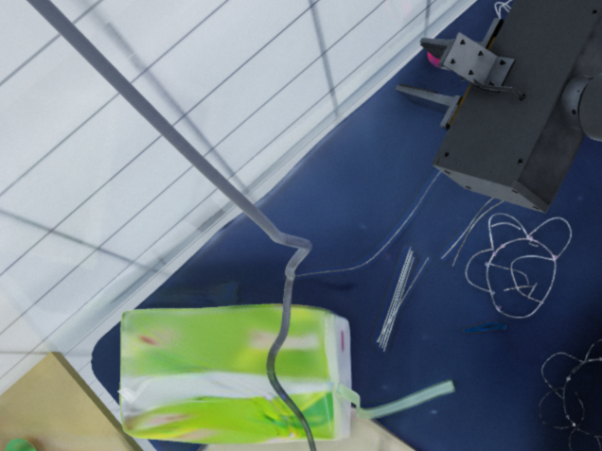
> Checking: how far is point (x=296, y=260) from my camera right now? Give it in centimeters.
58.5 cm
> Which is closer to the camera if you compare point (x=172, y=141) and point (x=550, y=108)?
Point (x=172, y=141)
> Which is nearest the camera out of point (x=242, y=446) and point (x=572, y=101)?
Point (x=572, y=101)
> For this image, determine the depth of point (x=224, y=329). Give it in centimeters.
81.1 cm
> Please compute the straight-line distance between point (x=550, y=108) and point (x=242, y=446). Give it in centimeters.
35.7 cm
> What's the range from the camera to point (x=212, y=355)? Give it in centimeters.
80.0 cm
